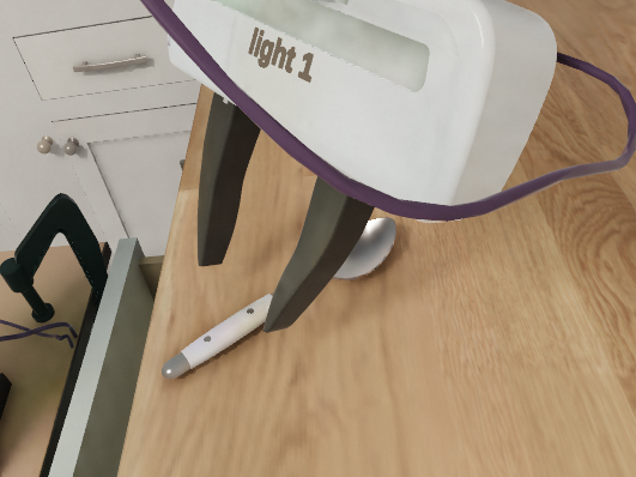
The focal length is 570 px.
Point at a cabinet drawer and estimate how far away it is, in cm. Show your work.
Pixel: (90, 52)
Opposite edges: (98, 24), (107, 90)
Size in the image = √((107 - 98)² + (90 - 24)²) = 67 px
True size ≈ 11.8 cm
Distance = focal length × true size / size in the image = 570 × 11.8 / 67 = 100.4 cm
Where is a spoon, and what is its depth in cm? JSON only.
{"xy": [256, 313], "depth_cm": 33.0}
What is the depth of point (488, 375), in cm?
29.3
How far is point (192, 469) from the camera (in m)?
0.286
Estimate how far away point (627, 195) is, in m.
0.361
